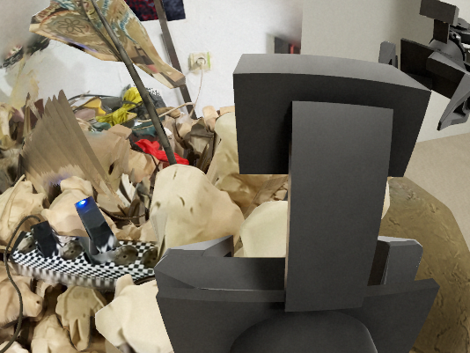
| jaw tips to the rough carving located at (72, 303) forward along the tool axis | 32 mm. |
| the black electronic box located at (90, 208) distance (gripper tips) | 250 mm. |
| left-right and up-down from the gripper axis to the rough carving located at (72, 303) | Left by 273 mm, down by 123 mm. |
| claw alignment to point (231, 139) | Left by 64 mm, up by 54 mm. |
| left or right from the fingertips to point (69, 246) | Left. |
| point (28, 265) distance from fingertips | 377 mm. |
| point (69, 246) vert. offset from the gripper axis, wrist cam | Down by 71 mm. |
